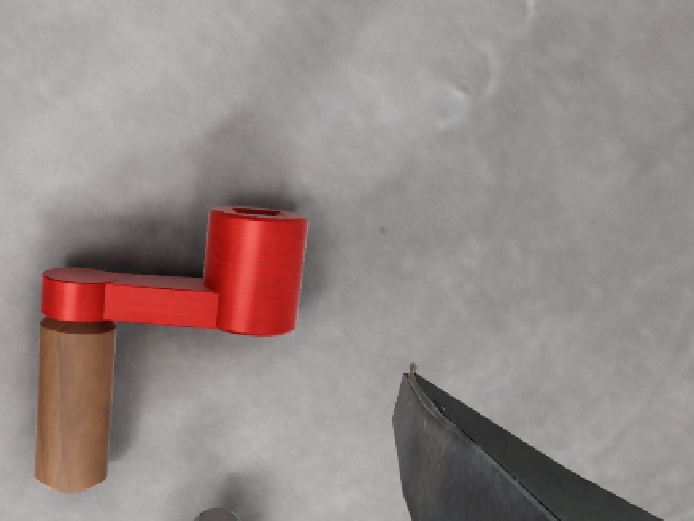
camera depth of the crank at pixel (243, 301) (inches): 6.5
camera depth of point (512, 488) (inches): 4.0
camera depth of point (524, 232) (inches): 8.2
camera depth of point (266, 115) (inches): 7.2
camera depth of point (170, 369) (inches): 7.3
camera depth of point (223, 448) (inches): 7.6
